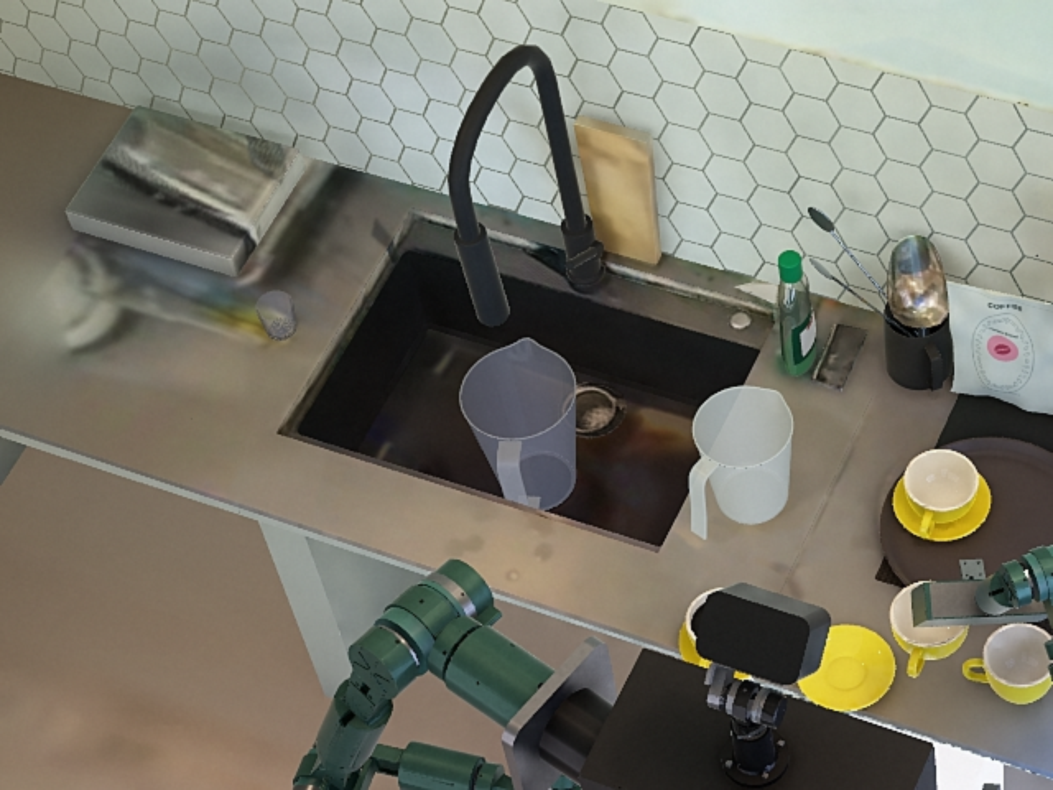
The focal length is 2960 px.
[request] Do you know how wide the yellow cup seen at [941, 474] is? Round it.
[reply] 0.1 meters.
